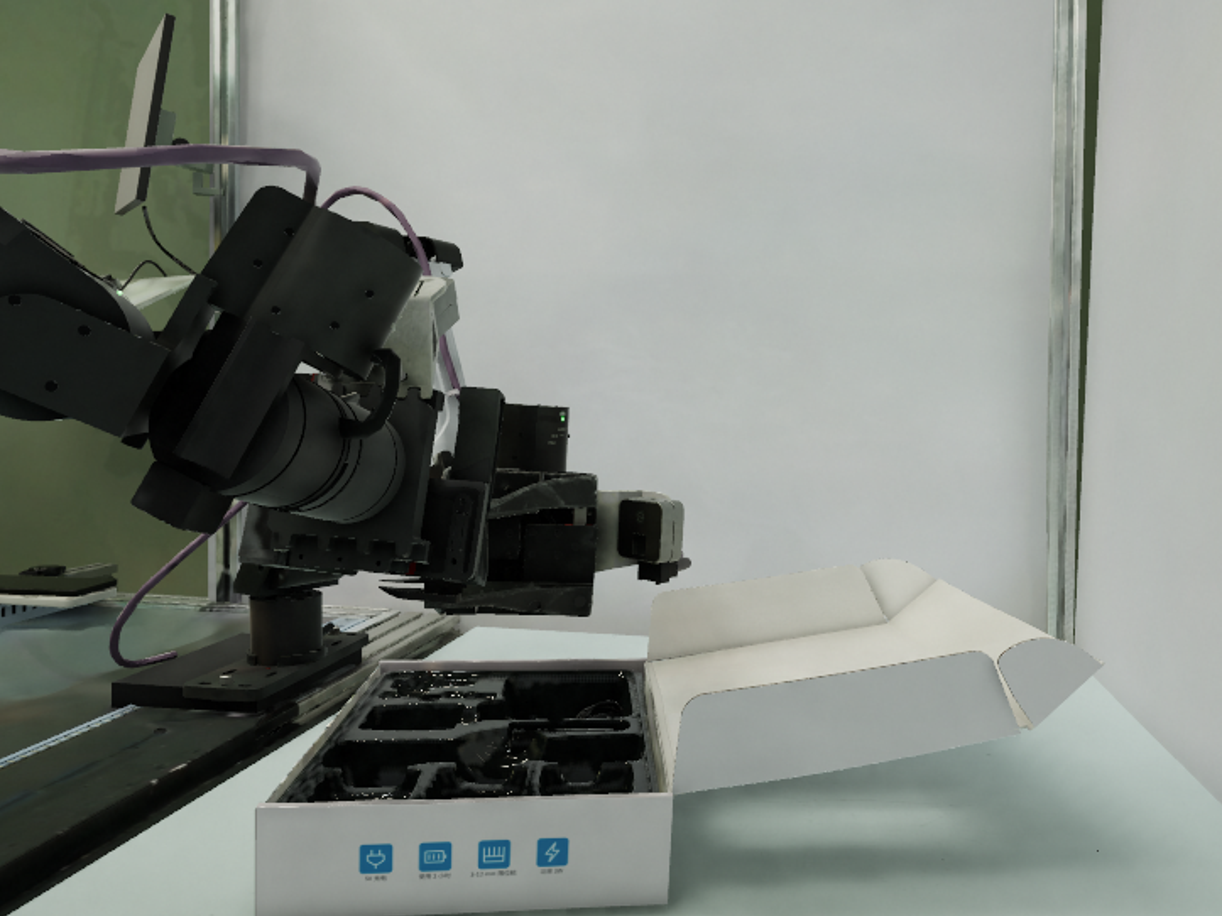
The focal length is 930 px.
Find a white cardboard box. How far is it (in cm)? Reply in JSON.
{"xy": [808, 634], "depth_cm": 78.3}
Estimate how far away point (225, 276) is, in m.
0.361
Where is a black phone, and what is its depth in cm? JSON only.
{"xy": [100, 583], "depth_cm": 107.9}
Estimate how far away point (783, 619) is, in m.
0.781
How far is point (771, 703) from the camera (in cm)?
50.7
